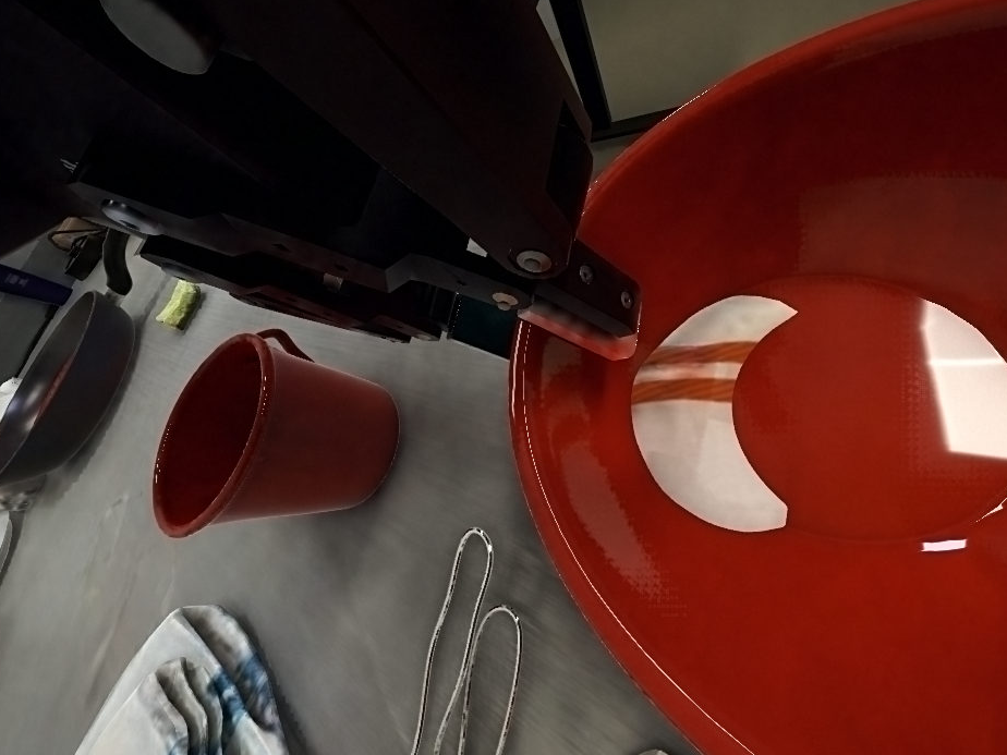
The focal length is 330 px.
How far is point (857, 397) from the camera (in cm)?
10.1
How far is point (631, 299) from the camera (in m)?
0.083
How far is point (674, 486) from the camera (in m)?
0.108
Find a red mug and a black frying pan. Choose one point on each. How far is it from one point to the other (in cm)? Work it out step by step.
Red mug: pixel (244, 441), depth ≈ 19.5 cm
Black frying pan: pixel (22, 459), depth ≈ 42.2 cm
Offset across the image ≈ 48.9 cm
Depth offset = 42.2 - 19.5 = 22.7 cm
Distance = √(offset across the image² + depth offset²) = √(48.9² + 22.7²) = 53.9 cm
